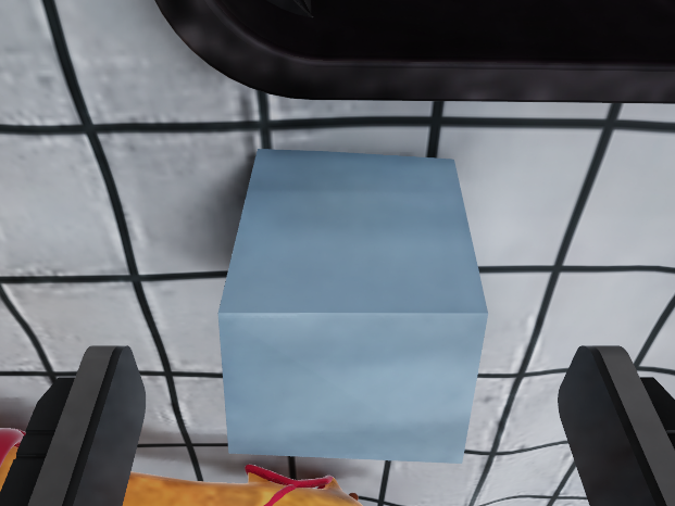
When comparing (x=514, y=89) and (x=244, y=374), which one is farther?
(x=244, y=374)

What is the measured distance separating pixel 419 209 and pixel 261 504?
142 mm

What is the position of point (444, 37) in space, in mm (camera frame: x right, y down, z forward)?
(15, -31, 83)

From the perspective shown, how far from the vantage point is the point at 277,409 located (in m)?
0.118

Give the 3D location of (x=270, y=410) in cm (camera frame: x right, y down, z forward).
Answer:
(-1.3, 3.1, 11.8)

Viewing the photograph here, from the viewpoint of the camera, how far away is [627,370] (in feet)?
0.350

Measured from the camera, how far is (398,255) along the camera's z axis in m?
0.111

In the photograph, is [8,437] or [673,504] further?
[8,437]

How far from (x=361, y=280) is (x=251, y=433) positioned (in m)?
0.044

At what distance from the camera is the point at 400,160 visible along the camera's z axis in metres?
0.134

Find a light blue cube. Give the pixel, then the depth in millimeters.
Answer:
[382,319], 101 millimeters

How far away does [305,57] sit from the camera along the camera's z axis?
7.6 cm

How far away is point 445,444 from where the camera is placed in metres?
0.127

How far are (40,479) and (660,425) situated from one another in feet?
0.321

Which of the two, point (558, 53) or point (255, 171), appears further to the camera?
point (255, 171)

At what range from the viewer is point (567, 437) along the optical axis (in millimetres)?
121

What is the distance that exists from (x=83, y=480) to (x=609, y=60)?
98 millimetres

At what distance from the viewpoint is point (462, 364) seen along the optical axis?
0.110 meters
